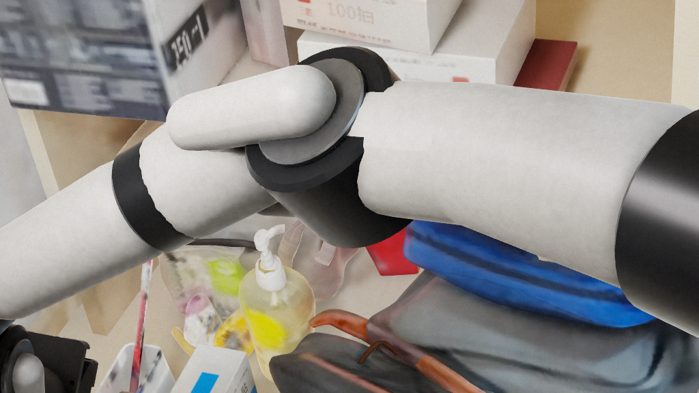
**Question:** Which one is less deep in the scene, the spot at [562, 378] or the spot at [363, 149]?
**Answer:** It looks like the spot at [363, 149] is nearer.

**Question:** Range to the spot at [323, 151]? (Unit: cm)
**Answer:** The camera is 56.7cm from the spot at [323, 151].

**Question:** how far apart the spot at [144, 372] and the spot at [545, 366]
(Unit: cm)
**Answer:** Looks like 37.4cm.

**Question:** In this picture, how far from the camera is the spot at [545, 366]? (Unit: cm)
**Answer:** Roughly 100.8cm from the viewpoint.

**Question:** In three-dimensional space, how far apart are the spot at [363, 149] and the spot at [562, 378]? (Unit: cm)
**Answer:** 50.5cm or so.

